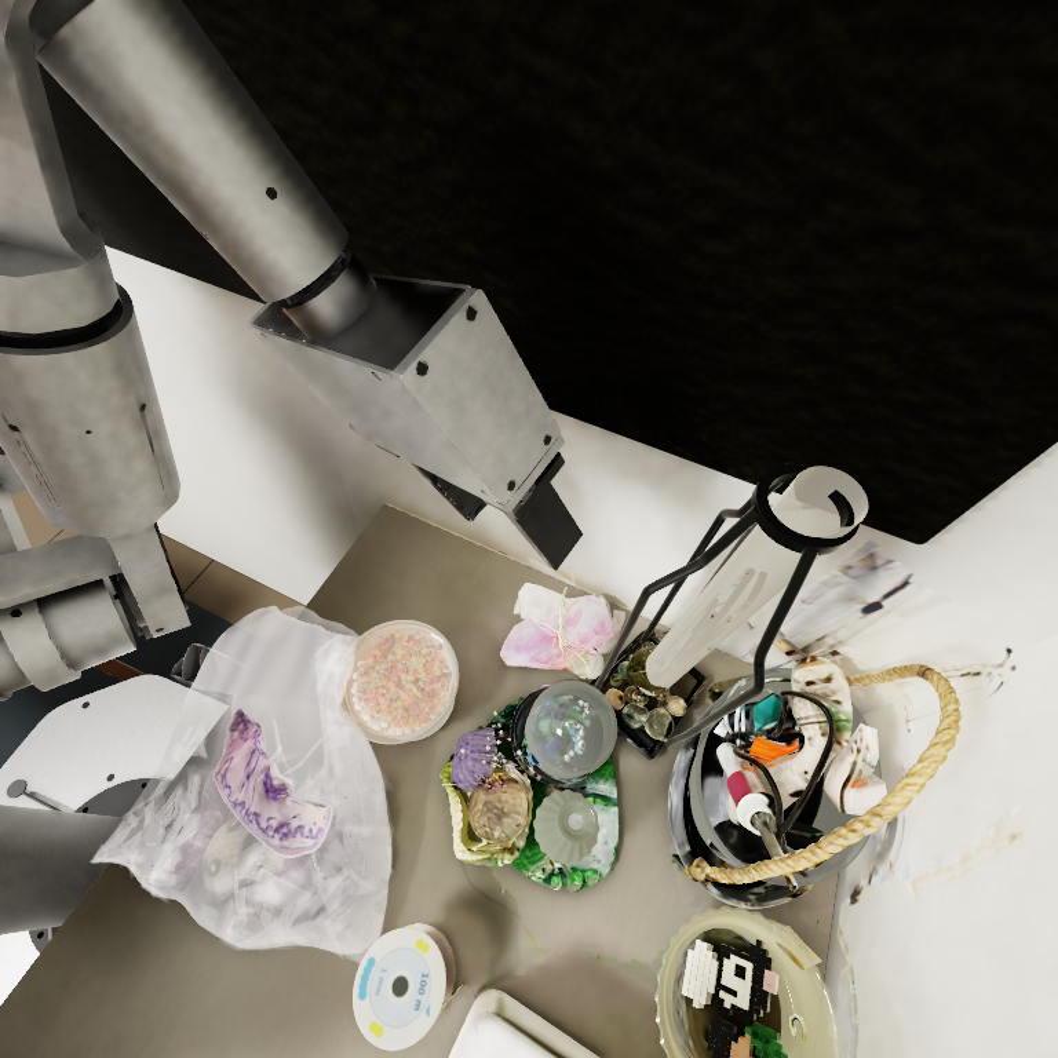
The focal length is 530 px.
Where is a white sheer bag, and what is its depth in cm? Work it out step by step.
Position in the image: (259, 756)
Opposite edges: (176, 726), (392, 847)
Size in pixels = √((392 - 176)² + (847 - 726)²) = 248 px
Real size ≈ 21.4 cm
Depth = focal length × real size / size in pixels = 530 × 21.4 / 248 = 45.7 cm
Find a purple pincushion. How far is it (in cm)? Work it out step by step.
Position in the image: (475, 763)
Opposite edges: (454, 751), (495, 766)
Size in pixels = √((495 - 454)² + (766 - 751)²) = 44 px
Real size ≈ 3.9 cm
Depth = focal length × real size / size in pixels = 530 × 3.9 / 44 = 47.0 cm
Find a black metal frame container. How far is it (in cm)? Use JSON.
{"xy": [831, 499], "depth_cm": 26.1}
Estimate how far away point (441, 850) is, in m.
0.47
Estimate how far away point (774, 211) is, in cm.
22.6
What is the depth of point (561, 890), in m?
0.46
